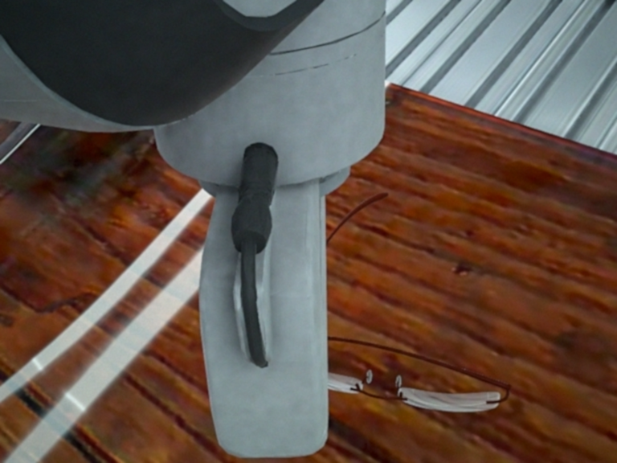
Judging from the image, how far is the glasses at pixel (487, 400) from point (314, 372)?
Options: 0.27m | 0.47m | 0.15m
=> 0.15m
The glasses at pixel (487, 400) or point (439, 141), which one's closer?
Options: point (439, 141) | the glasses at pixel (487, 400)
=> the glasses at pixel (487, 400)
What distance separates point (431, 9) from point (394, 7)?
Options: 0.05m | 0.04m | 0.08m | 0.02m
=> 0.04m
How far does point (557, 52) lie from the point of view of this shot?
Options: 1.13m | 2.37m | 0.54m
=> 0.54m
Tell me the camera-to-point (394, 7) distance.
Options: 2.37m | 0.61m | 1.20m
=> 0.61m
